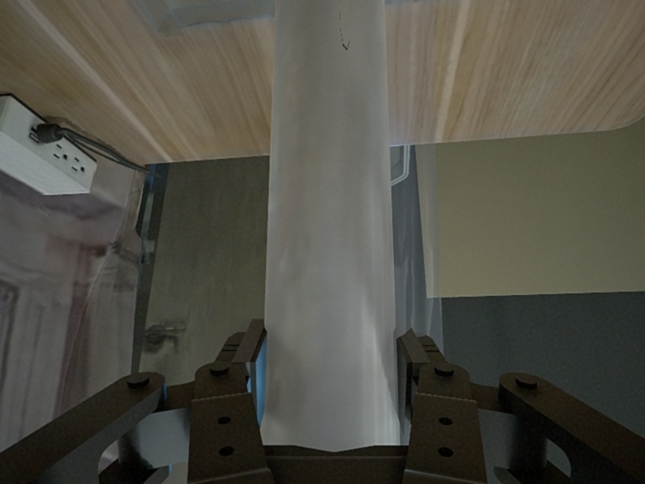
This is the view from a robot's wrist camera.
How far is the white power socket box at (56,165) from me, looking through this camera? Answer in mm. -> Roughly 499 millimetres
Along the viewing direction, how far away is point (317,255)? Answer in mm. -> Roughly 131 millimetres
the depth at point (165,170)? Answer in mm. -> Roughly 1949 millimetres
